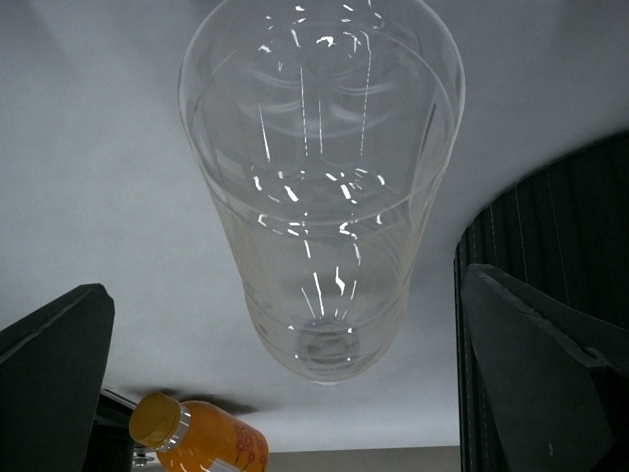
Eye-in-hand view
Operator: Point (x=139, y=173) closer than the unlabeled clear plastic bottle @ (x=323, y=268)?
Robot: no
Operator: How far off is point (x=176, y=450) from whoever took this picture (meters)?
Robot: 0.495
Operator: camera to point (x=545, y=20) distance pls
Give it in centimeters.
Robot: 16.2
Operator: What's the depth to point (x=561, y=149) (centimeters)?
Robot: 21.3
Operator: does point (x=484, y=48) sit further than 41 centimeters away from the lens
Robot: no
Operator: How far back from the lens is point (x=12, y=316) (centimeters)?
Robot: 35.3
